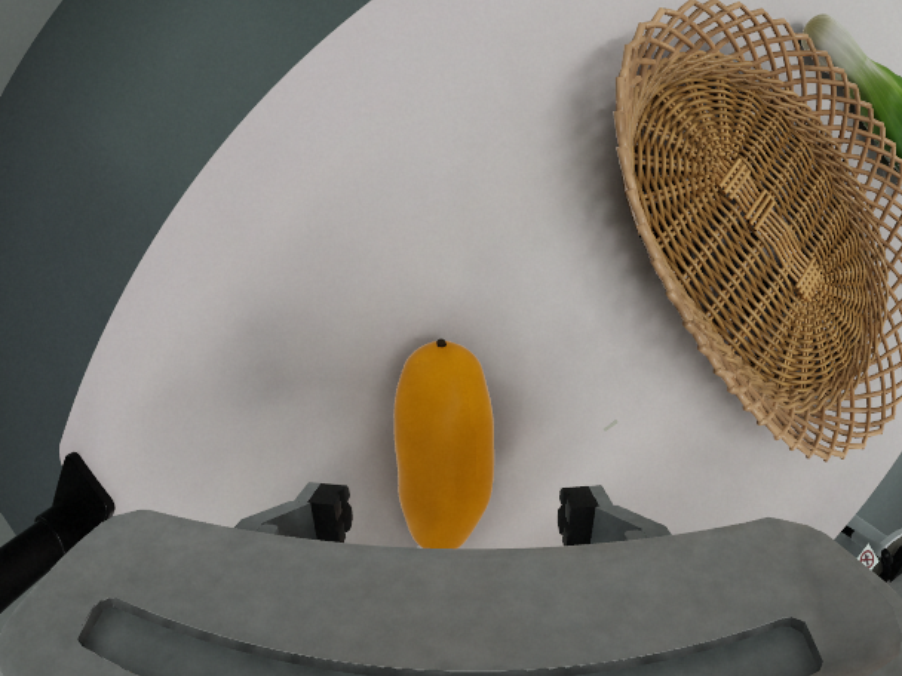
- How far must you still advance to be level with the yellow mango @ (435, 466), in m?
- 0.057 metres
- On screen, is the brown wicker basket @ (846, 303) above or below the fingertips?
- above
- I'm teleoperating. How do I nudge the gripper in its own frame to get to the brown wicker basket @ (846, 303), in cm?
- right: 28.9 centimetres, up: 7.6 centimetres and forward: 10.1 centimetres
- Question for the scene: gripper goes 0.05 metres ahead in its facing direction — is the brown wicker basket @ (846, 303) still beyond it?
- yes
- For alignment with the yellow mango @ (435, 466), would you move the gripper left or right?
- left
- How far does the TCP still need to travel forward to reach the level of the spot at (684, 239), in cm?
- 10.0 centimetres
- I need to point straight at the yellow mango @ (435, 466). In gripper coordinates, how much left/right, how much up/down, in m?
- left: 0.012 metres and down: 0.012 metres
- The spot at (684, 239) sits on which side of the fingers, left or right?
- right
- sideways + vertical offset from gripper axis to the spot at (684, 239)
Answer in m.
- right: 0.133 metres and up: 0.106 metres
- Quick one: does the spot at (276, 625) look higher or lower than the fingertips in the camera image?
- lower
